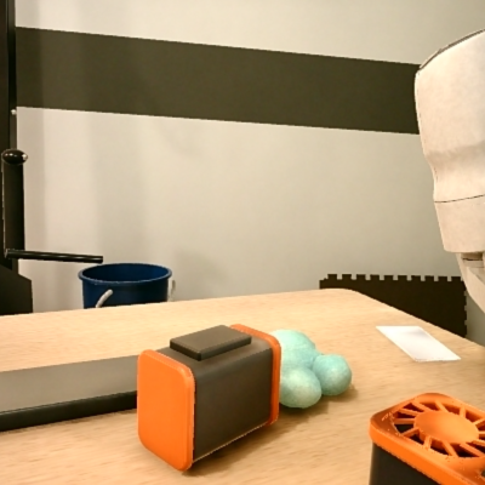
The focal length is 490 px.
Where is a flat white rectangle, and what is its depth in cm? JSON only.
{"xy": [410, 341], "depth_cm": 59.7}
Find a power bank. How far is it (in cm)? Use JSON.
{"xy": [115, 381], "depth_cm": 41.7}
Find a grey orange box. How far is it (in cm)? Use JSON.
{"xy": [200, 375], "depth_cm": 32.1}
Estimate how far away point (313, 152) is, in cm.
175.2
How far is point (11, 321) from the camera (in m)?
0.593
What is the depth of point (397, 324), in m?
0.668
